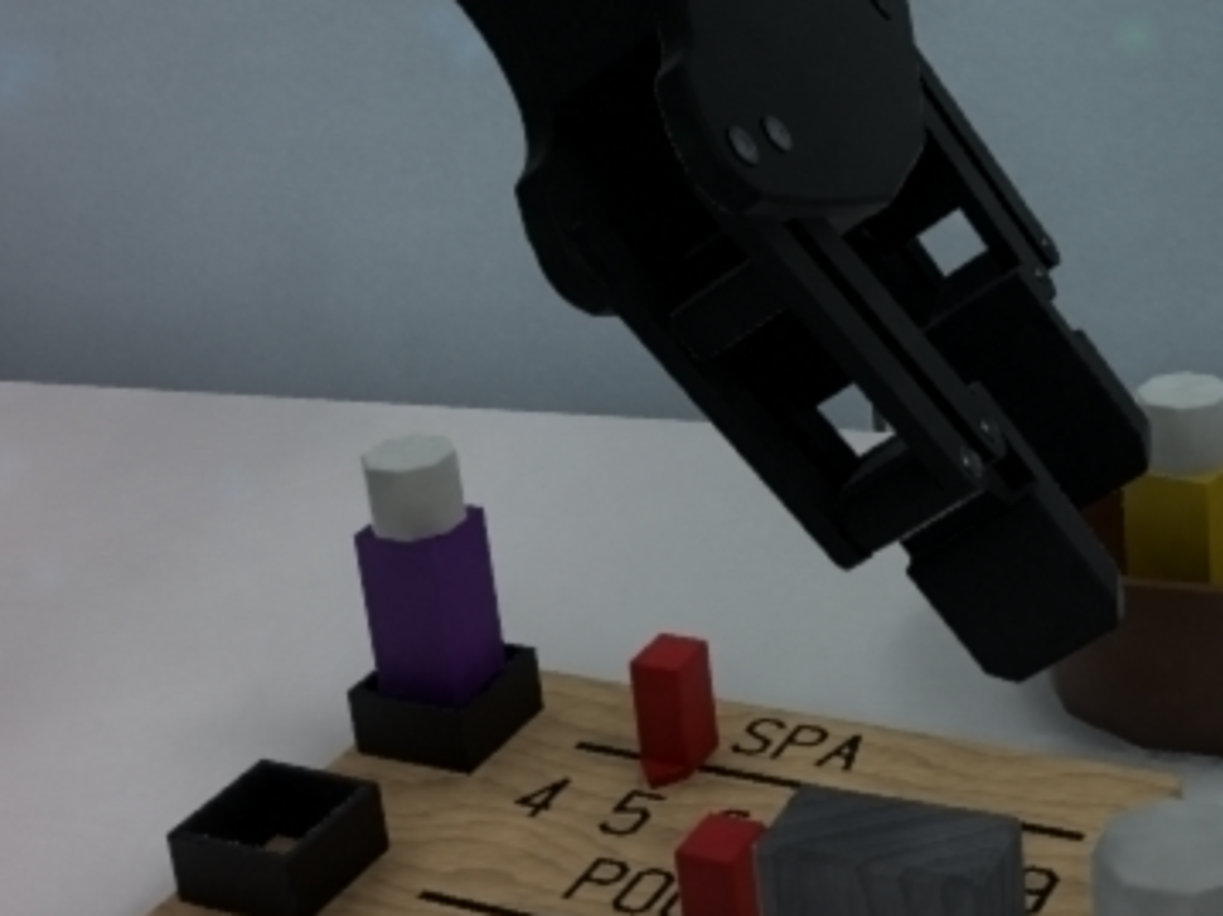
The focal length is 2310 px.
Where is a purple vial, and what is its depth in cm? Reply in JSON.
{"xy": [413, 549], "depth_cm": 47.5}
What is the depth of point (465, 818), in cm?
46.6
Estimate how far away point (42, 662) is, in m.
0.576
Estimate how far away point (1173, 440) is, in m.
0.478
